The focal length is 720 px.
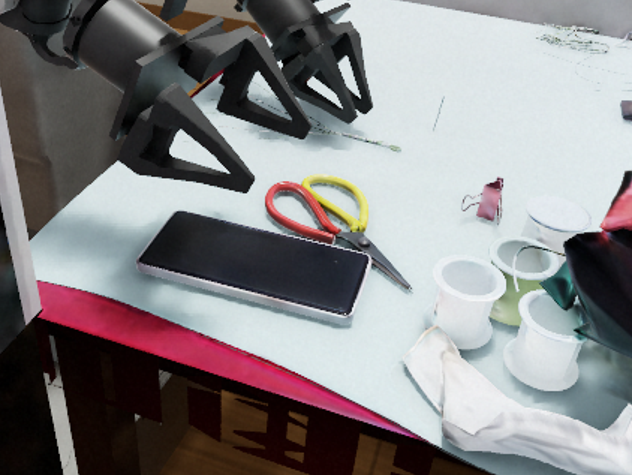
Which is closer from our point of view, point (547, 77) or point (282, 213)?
point (282, 213)

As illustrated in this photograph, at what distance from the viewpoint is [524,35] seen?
1.01 metres

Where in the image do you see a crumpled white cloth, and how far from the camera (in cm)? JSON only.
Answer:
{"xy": [450, 381], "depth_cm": 45.8}

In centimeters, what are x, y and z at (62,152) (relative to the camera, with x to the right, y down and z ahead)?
(-31.2, -10.5, 86.1)

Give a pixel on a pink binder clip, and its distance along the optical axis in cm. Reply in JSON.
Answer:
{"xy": [488, 204], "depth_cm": 62.1}

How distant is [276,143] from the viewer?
0.71m

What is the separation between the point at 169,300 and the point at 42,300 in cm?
9.0

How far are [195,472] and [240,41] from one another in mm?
941

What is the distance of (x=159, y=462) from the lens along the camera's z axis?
1.17 metres

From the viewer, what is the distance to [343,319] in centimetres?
50.2

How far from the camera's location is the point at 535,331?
0.46 metres

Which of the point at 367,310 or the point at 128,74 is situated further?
the point at 367,310

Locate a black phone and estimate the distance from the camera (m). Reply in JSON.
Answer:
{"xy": [340, 271], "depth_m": 0.538}

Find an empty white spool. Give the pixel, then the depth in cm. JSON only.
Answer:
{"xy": [462, 289], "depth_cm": 52.2}

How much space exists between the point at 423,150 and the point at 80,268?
0.36 metres

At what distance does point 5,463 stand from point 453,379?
0.32 m

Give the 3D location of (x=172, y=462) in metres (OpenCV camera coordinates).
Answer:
(-0.253, 0.396, 1.264)

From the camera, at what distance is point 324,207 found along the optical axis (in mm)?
615

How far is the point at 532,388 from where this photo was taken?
47.6 centimetres

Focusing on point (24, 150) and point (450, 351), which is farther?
point (24, 150)

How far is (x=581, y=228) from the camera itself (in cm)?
54.8
